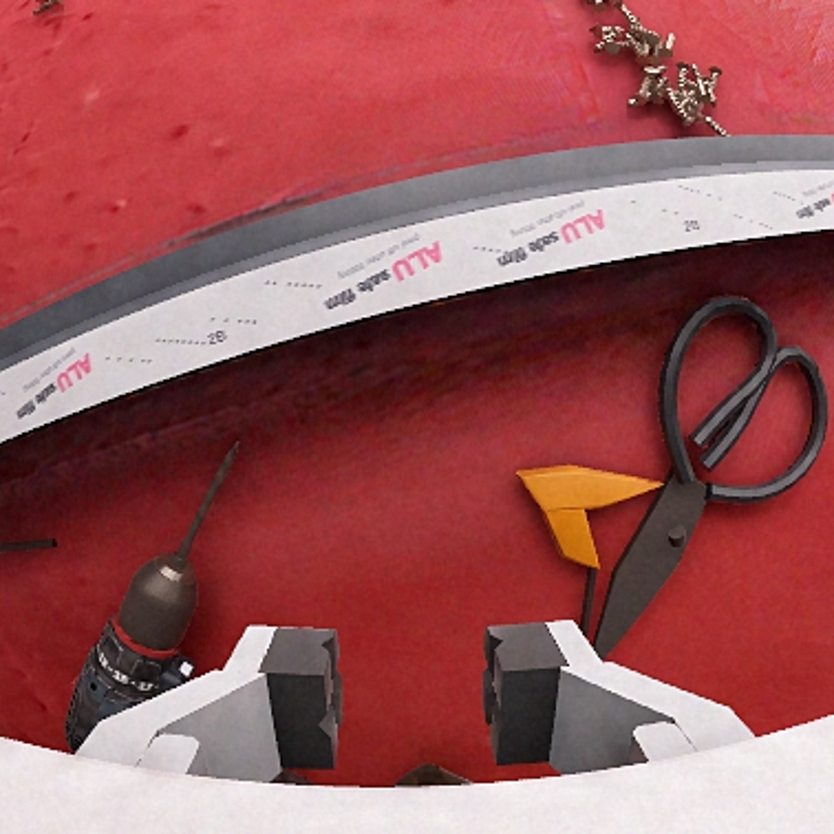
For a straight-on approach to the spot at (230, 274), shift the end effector 6.5 cm left and 8.5 cm up.
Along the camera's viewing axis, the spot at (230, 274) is 19.0 cm out.
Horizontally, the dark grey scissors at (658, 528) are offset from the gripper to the right.
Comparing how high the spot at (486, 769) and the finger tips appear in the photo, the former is lower.
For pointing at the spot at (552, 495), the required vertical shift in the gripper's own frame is down.
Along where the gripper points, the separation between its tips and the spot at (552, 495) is 16.6 cm.
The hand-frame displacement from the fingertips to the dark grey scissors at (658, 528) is 13.1 cm right, 3.3 cm down and 17.1 cm forward.
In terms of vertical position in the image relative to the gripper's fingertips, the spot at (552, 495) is further up.
